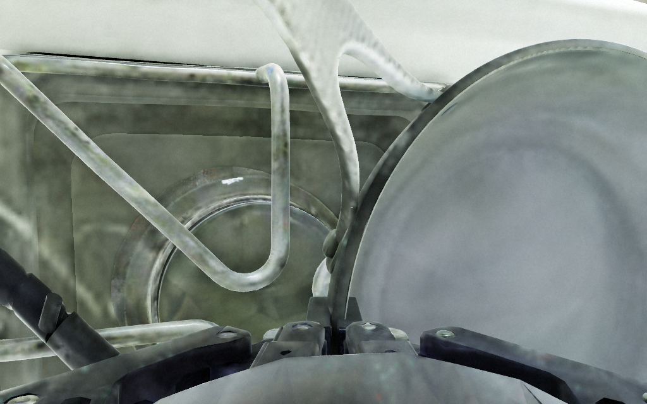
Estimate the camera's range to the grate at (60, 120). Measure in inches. 7.1 in
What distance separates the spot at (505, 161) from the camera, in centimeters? 22.3 cm
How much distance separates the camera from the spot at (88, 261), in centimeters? 23.8 cm
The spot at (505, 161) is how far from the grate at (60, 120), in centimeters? 17.0 cm
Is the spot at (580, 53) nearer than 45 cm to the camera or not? Yes
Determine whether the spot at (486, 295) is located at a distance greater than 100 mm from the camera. Yes
